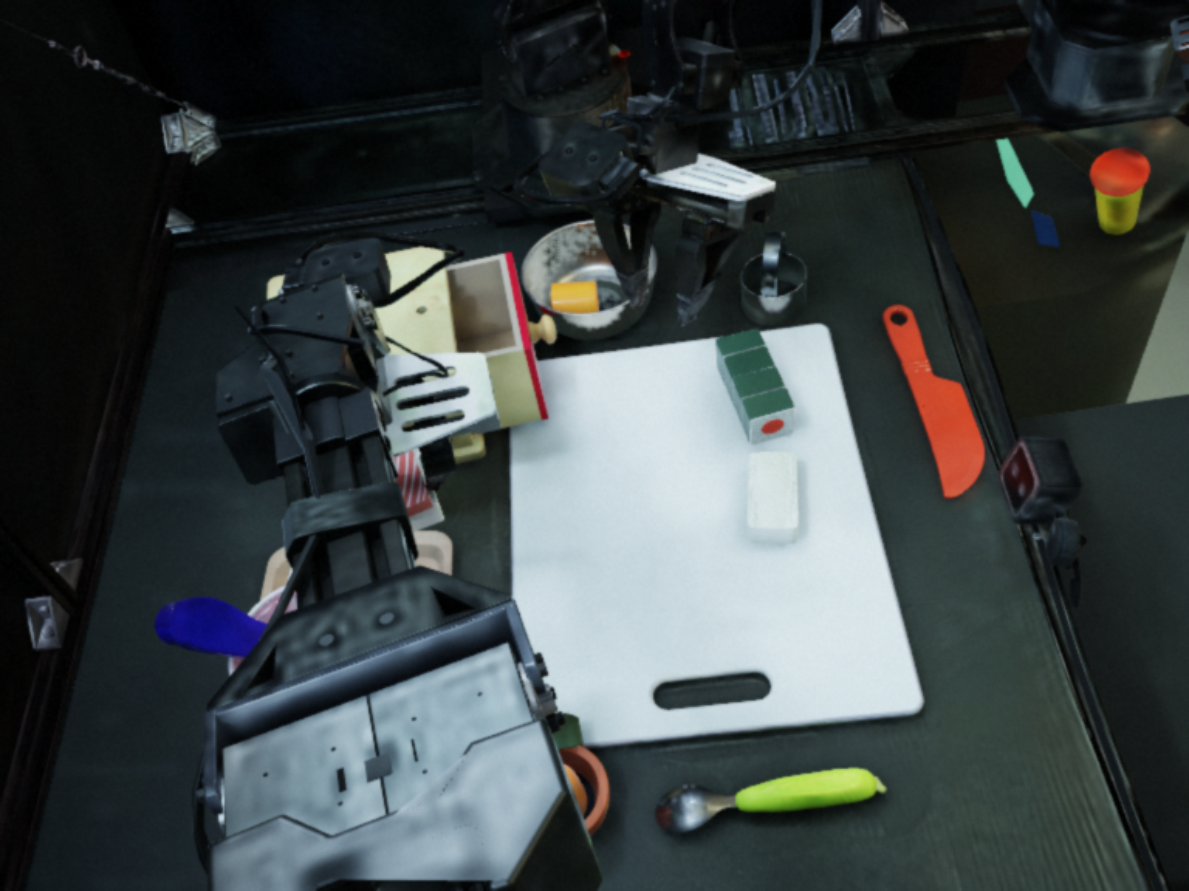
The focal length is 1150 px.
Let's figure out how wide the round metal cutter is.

About 59 mm across.

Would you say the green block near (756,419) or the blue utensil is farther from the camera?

Farther: the green block

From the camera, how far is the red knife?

The red knife sits about 893 mm away.

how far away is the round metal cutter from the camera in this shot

Looks like 1002 mm.

